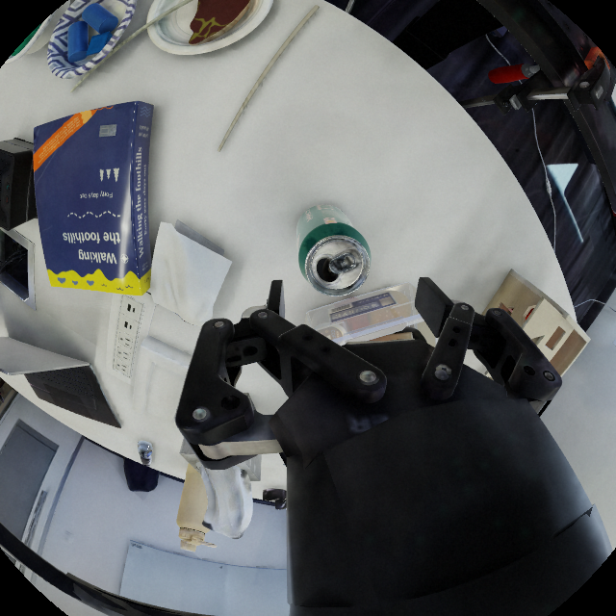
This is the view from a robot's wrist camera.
(1) What's the distance to the white tissue seen at (x=194, y=263) from the camera position in cm? Just the number.
Solution: 29
(2) What's the distance to the blue book seen at (x=95, y=250) from the camera position in cm? Just the number.
Solution: 27
(3) What's the distance to the laptop seen at (x=68, y=378) from the camera position in cm? Just the number.
Solution: 43
(4) What's the distance to the green soda can seen at (x=337, y=251) from the camera position in cm? Just the number.
Solution: 21
(5) What's the distance to the spot at pixel (x=222, y=383) from the camera position in cm? Just the number.
Solution: 8
(6) What's the distance to the spot at pixel (x=524, y=378) from the camera position in cm? Just the number.
Solution: 7
(7) what depth is the spot at pixel (x=180, y=532) at
(in cm) Just the number.
Solution: 44
